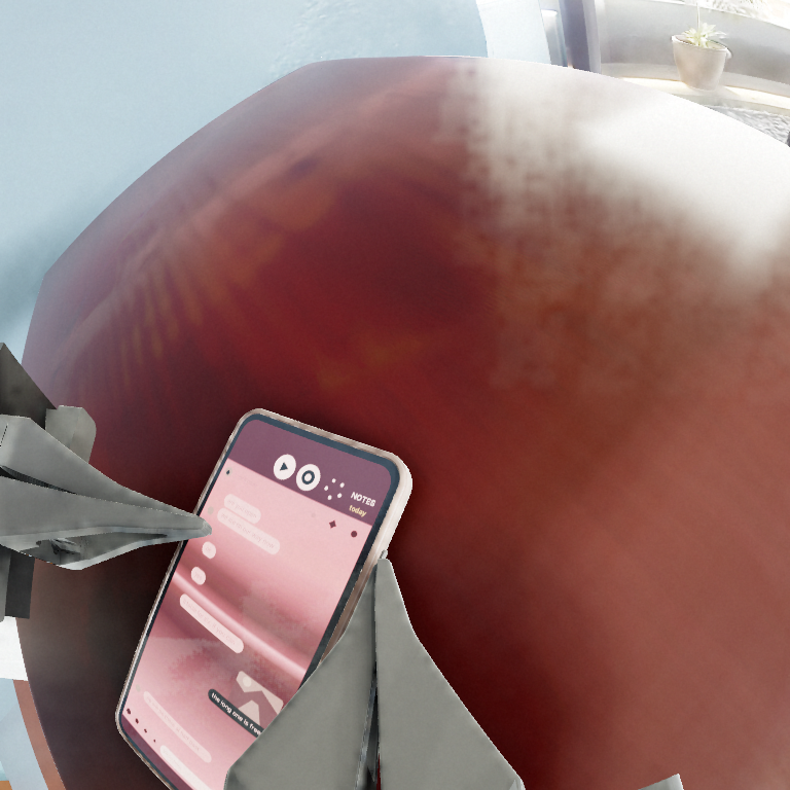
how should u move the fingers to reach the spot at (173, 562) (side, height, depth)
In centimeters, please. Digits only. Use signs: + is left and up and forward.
8.3, -2.0, 1.2
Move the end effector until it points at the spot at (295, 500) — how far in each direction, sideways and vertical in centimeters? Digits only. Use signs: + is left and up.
2.9, 0.8
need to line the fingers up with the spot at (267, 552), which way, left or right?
left
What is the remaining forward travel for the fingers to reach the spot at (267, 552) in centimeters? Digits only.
1.0
